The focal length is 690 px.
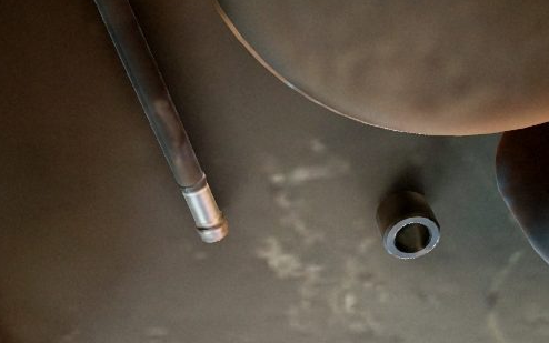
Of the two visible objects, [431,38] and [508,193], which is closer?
[431,38]

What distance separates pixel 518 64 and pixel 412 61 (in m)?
0.022

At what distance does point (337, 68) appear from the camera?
135 millimetres

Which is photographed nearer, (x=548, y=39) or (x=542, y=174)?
(x=548, y=39)

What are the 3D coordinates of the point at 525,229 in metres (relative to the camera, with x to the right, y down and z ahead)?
(0.076, 0.018, 0.207)

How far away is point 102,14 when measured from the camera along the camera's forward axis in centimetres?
24.8

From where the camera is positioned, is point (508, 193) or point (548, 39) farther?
point (508, 193)

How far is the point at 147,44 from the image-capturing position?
0.258 metres

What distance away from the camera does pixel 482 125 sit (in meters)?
0.146

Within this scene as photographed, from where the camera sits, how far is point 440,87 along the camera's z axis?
140 mm

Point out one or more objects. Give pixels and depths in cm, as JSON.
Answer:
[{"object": "short hollow cylinder", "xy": [408, 217], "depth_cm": 29.9}]

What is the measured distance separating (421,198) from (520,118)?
0.168m

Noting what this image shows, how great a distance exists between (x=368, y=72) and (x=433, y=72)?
1.3 cm

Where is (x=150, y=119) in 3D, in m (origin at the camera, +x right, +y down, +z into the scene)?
(-0.048, -0.020, 0.271)

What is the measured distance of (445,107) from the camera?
0.142 meters

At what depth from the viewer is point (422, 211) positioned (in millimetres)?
301

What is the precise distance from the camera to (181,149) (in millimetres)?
278
